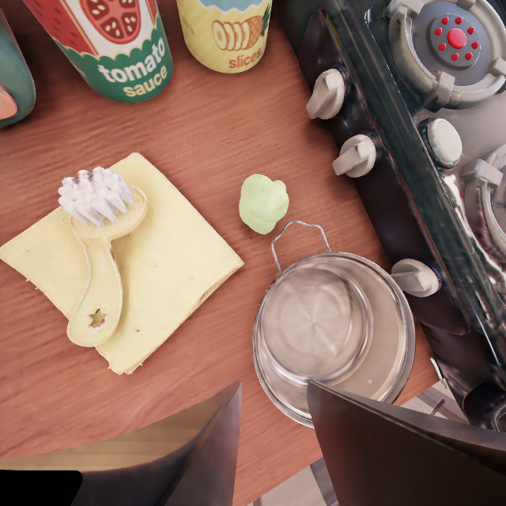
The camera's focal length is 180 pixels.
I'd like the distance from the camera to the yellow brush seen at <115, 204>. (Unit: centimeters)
9.2
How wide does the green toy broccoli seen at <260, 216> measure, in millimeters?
30
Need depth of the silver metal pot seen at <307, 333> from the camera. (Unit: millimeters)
132
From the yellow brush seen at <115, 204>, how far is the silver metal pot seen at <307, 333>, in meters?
0.144
